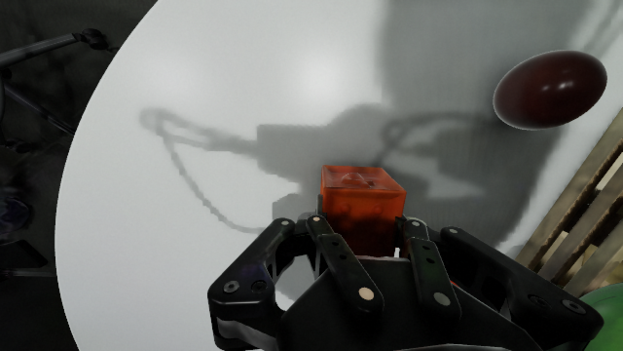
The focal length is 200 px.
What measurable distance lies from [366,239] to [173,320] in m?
0.283

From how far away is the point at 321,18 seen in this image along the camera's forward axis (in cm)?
15.7

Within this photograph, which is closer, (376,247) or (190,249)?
(376,247)

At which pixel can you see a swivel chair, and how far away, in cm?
(96, 39), 77.6 cm

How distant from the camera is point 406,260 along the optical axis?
0.310 ft

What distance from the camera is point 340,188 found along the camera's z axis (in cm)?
12.8

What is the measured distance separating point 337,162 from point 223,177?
11.3cm

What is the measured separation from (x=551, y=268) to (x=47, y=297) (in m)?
1.898

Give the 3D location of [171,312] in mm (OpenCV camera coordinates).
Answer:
(-177, 174, 253)

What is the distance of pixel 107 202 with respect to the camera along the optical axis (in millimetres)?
209

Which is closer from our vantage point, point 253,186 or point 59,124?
point 253,186

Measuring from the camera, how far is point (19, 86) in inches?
34.89

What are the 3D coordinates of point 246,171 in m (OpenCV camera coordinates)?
(-0.063, -0.004, 0.196)

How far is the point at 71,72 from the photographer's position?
0.863 metres

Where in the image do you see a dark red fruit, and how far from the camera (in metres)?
[536, 92], 0.129 metres

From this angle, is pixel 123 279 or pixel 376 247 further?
pixel 123 279

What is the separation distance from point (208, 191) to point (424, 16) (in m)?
0.243

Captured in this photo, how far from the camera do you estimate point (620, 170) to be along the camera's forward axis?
0.531ft

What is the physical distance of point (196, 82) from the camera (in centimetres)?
17.3
